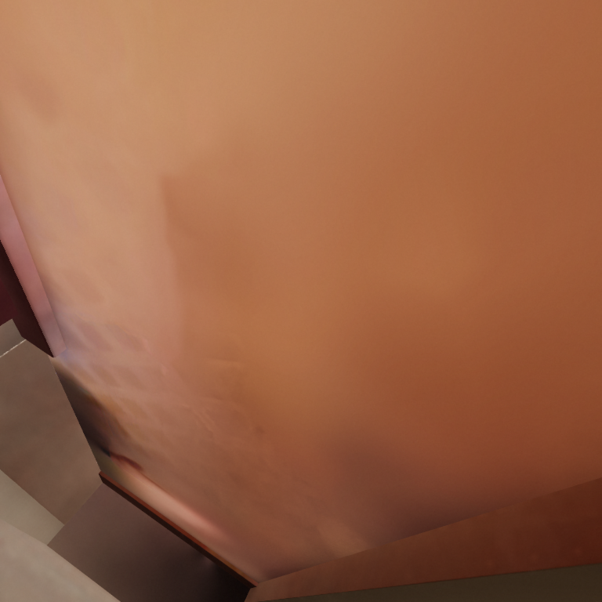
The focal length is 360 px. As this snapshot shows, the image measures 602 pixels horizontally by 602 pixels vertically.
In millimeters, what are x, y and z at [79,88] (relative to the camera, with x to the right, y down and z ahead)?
(-144, -138, 231)

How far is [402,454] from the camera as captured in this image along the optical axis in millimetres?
315

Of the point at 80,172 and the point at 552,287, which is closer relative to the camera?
the point at 552,287

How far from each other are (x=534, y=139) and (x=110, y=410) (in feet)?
2.411

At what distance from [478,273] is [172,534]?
1370mm

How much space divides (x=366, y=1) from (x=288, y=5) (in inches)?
1.37

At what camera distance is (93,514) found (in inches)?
45.45

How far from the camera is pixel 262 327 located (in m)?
0.296

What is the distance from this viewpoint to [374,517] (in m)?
0.422

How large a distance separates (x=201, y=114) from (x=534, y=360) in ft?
0.768

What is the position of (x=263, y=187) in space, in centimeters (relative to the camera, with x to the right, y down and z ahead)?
(-2.2, -6.8, 21.3)

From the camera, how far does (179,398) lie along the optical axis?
0.473m

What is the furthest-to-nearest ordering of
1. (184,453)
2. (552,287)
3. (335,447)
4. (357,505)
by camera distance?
(184,453), (357,505), (335,447), (552,287)

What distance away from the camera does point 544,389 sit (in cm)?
20.9

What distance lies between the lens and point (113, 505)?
3.886 feet

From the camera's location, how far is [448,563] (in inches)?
12.61

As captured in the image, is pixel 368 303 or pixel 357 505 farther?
pixel 357 505

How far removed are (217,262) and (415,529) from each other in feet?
1.180

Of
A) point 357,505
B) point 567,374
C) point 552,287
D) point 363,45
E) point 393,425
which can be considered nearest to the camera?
point 363,45

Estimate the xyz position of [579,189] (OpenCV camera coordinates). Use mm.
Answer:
(113, -45, 145)

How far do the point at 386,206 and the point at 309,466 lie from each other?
1.107 feet

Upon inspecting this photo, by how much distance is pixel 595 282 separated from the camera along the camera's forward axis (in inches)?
6.40
